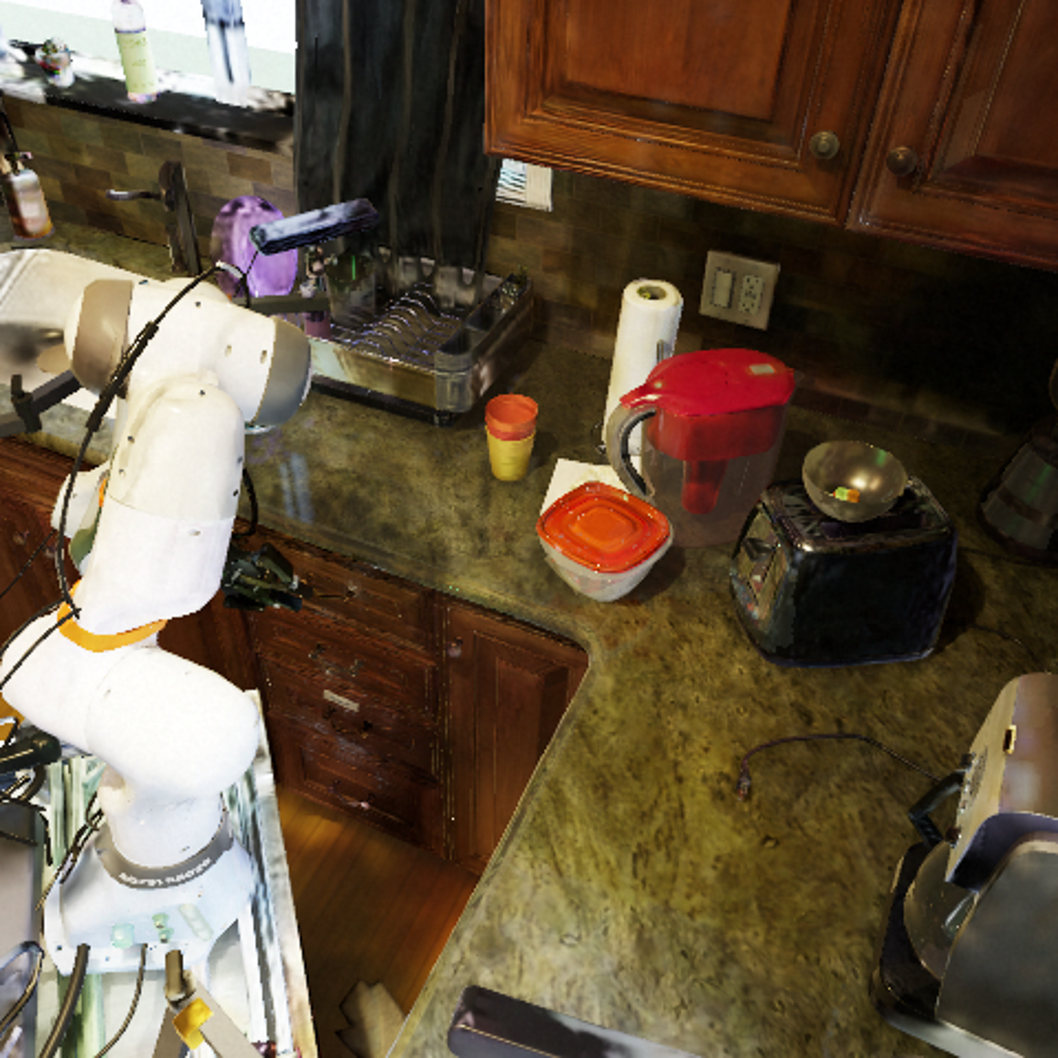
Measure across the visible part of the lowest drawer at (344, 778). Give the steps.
Real span ≈ 36.7 cm
Edges: (273, 747), (442, 821)
Span in the image = √((442 - 273)² + (821 - 747)²) = 184 px
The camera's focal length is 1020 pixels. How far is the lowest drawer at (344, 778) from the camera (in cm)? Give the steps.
Depth = focal length · real span / span in the image = 1020 · 36.7 / 184 = 203.4 cm
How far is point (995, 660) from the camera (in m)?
1.336
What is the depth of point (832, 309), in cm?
161.5
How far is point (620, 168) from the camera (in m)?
1.204
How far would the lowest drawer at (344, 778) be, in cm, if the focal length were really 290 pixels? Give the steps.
Depth = focal length · real span / span in the image = 290 · 36.7 / 184 = 57.8 cm
